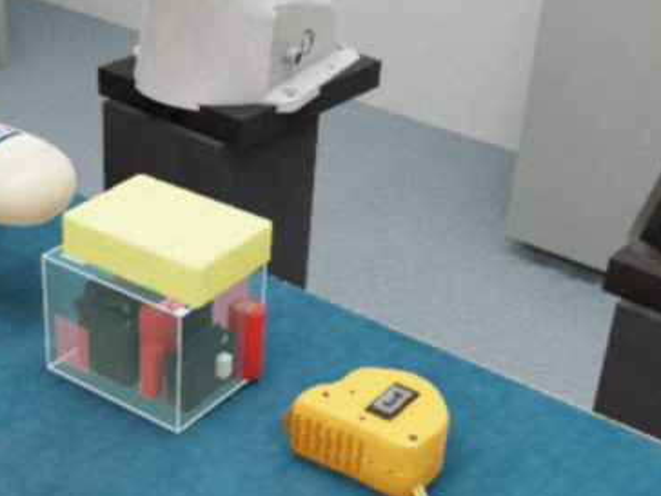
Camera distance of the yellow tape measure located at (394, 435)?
65 cm
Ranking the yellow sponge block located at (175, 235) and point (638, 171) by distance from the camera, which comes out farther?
Point (638, 171)
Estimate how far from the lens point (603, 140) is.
221 cm
